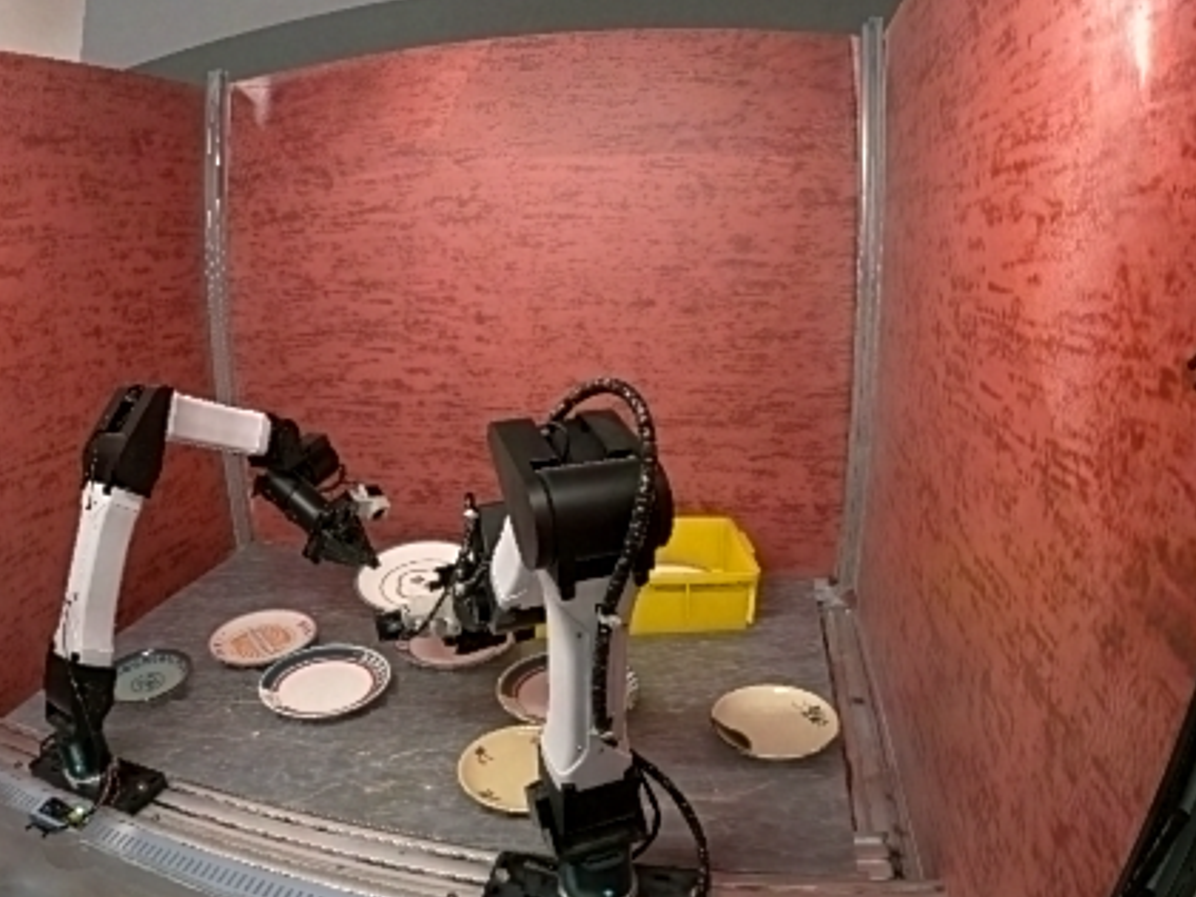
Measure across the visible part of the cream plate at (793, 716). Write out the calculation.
True size ≈ 14.8 cm
Edges: (712, 723), (837, 723)
Size in the image = 837 - 712 = 125 px
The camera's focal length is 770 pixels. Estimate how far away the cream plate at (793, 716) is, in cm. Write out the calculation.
Depth = focal length × true size / size in the image = 770 × 14.8 / 125 = 91.2 cm
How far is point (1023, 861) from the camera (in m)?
0.45
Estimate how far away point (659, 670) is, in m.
1.01
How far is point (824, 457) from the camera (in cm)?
128.1
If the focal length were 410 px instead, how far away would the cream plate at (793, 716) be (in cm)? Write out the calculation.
Depth = focal length × true size / size in the image = 410 × 14.8 / 125 = 48.5 cm
